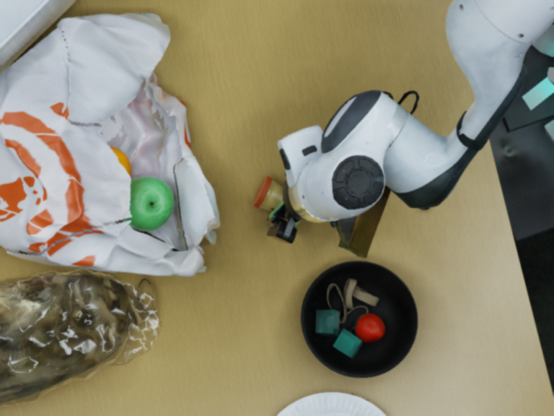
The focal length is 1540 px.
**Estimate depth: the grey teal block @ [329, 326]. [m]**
~2.25 metres.

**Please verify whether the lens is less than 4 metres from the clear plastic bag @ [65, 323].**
Yes.

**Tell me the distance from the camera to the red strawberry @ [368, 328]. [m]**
~2.25 metres.

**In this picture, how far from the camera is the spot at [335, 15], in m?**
~2.38 metres.

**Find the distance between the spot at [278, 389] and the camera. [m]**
~2.27 metres.

